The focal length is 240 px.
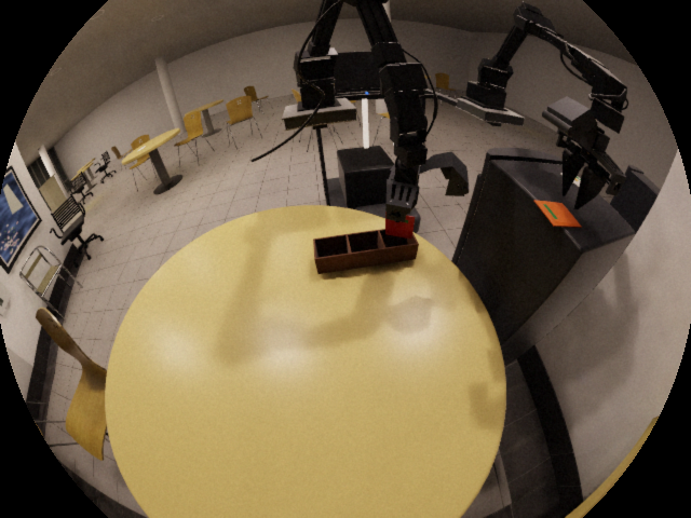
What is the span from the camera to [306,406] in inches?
14.36

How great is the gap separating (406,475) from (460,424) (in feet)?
0.413

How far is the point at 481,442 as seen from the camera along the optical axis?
0.283 metres

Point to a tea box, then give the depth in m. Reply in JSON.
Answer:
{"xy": [374, 241], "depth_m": 0.603}

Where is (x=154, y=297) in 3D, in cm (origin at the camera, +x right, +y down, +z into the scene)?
(-55.4, 11.1, 54.5)

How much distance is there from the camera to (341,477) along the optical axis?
275 mm

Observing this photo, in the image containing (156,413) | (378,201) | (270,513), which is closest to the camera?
(270,513)

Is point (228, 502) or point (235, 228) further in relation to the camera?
point (235, 228)

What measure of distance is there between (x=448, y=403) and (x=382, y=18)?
65.5 centimetres

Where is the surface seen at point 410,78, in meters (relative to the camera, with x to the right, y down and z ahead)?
(0.099, -0.273, 0.286)

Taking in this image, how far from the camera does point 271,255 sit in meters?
0.622

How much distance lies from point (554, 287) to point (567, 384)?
33.41 inches

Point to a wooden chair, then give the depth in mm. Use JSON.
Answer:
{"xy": [94, 369], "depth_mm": 606}

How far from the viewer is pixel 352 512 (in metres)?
0.229

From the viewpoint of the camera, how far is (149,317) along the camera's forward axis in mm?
498

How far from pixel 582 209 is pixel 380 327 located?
0.471 m

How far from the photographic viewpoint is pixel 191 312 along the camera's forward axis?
1.669 feet

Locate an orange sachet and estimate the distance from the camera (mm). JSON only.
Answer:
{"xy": [553, 210], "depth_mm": 280}

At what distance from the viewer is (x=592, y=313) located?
53.9 centimetres

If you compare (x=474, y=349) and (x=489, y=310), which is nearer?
(x=474, y=349)
